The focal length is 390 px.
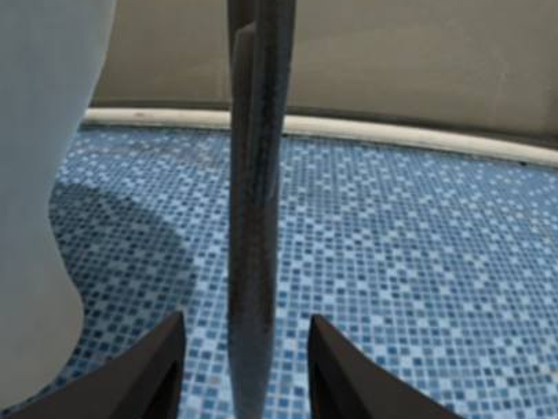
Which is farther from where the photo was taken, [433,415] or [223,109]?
[223,109]

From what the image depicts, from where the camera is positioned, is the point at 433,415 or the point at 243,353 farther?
the point at 243,353

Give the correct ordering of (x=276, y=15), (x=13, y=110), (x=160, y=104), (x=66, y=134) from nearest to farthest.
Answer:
1. (x=276, y=15)
2. (x=13, y=110)
3. (x=66, y=134)
4. (x=160, y=104)

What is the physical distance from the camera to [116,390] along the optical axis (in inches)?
2.30

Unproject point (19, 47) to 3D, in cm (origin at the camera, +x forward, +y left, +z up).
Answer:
(11.8, 9.8, 6.3)

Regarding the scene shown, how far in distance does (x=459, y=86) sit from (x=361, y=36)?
0.812 ft

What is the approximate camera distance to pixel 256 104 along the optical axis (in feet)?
0.202

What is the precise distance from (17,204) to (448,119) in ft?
2.827

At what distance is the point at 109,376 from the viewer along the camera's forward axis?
63 millimetres

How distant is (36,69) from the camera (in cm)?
13.4

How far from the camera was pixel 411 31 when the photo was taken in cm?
72.7

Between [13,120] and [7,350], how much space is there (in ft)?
0.680

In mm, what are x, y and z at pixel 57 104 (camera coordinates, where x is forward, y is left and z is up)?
(162, 106, 51)

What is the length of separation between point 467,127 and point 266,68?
0.878 metres

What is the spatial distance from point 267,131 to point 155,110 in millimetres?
708

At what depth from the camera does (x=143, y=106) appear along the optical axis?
2.748 feet

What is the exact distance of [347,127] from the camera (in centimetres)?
69.0

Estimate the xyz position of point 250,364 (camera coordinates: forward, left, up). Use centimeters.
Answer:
(10.9, 0.8, -4.6)

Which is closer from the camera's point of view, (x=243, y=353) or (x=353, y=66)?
(x=243, y=353)

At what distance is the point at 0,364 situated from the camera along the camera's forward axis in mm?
239

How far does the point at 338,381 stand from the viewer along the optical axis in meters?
0.075

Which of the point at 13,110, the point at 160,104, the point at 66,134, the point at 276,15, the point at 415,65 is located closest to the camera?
the point at 276,15

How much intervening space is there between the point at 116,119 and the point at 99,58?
580mm
